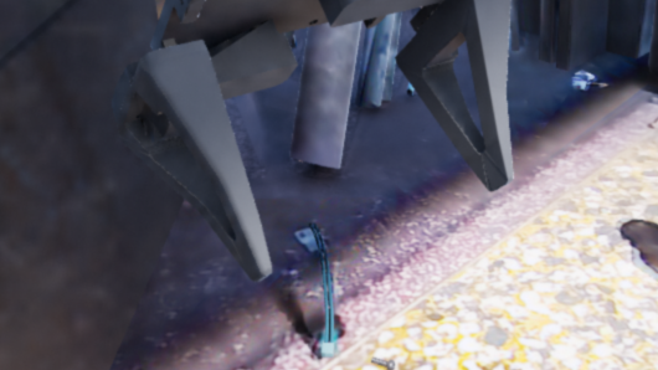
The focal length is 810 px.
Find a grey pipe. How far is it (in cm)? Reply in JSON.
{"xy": [329, 127], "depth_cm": 72.1}
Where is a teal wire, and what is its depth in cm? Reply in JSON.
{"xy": [329, 351], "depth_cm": 53.1}
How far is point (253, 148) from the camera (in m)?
0.806
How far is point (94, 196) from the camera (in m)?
0.455
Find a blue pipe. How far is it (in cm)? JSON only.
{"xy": [370, 90], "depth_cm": 85.7}
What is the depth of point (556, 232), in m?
0.644
